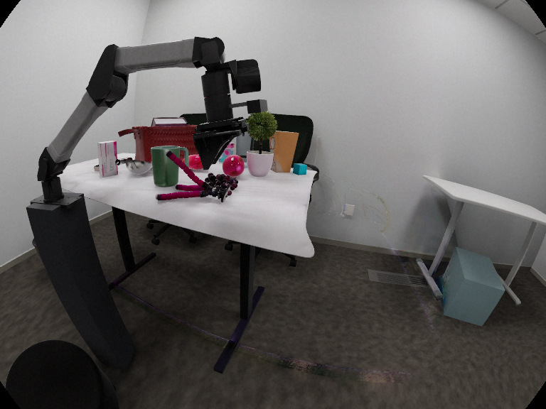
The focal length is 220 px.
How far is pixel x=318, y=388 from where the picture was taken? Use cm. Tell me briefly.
Somewhere near 66.7 centimeters.
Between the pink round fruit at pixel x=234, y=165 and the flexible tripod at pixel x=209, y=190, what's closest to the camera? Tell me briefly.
The flexible tripod.
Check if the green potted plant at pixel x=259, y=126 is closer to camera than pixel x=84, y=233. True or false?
false
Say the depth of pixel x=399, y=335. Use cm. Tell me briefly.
I'd say 90.9 centimeters.
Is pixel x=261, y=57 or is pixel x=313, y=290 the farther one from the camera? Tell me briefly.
Pixel x=261, y=57 sits farther back.
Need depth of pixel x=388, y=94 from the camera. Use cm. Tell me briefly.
The camera is 136.3 centimeters from pixel x=388, y=94.
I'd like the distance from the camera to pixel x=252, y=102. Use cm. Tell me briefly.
The camera is 38.4 centimeters from pixel x=252, y=102.
